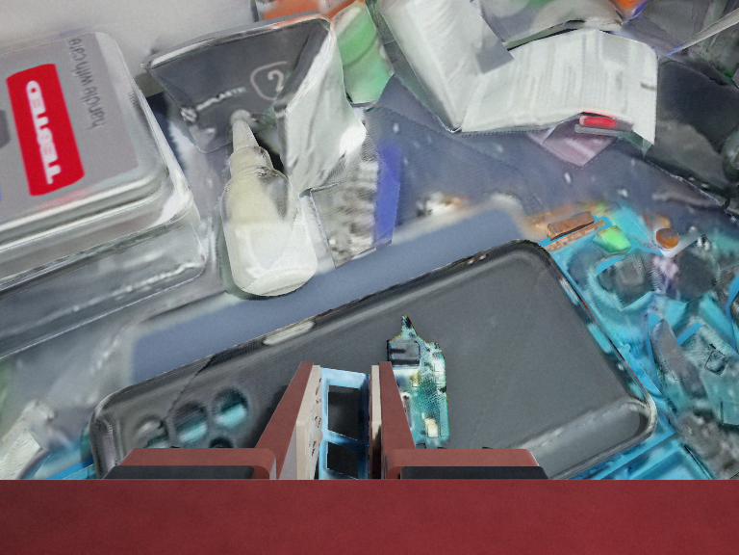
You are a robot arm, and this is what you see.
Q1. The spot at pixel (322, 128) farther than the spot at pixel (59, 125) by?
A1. Roughly 0.031m farther from the camera.

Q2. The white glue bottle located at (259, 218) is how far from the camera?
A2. Depth: 0.204m.

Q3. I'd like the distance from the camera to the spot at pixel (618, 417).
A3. Maybe 0.186m.

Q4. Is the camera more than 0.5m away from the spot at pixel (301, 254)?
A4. nope

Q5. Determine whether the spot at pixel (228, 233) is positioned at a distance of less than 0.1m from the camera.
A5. nope

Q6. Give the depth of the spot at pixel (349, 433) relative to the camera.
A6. Estimated at 0.183m.

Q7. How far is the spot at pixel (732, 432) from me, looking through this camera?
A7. The depth is 0.190m.

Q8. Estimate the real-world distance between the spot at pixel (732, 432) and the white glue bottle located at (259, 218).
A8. roughly 0.179m

